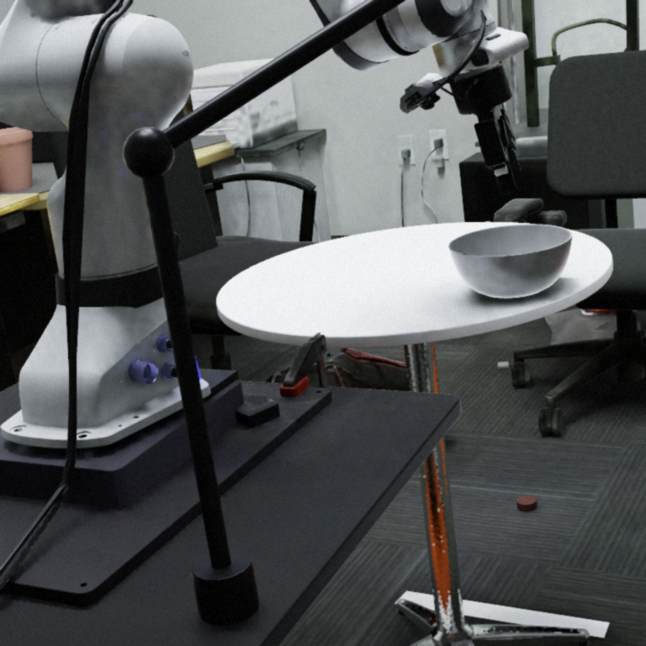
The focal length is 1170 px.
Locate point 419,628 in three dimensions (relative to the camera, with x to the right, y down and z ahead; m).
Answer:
(0.179, 0.569, 2.180)

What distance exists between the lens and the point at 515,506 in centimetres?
259.1

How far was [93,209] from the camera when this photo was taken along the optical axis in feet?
3.73

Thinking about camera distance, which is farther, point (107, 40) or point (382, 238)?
point (382, 238)

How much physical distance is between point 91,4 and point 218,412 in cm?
43.1

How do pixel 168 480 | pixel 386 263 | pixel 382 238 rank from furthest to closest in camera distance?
pixel 382 238
pixel 386 263
pixel 168 480

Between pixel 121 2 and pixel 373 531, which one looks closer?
pixel 121 2

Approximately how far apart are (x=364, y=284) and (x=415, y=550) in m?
0.89

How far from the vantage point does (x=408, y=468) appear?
3.702ft

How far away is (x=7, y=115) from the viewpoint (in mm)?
1169

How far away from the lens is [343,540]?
1.00 meters

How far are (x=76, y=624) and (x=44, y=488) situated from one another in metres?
0.22

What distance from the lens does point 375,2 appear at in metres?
0.83

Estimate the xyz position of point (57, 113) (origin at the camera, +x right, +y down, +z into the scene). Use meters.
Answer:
(-0.255, -0.201, 1.124)

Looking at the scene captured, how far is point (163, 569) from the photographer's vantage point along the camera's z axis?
0.99 metres

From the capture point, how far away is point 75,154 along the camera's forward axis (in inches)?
41.45

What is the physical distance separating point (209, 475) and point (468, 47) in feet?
2.72
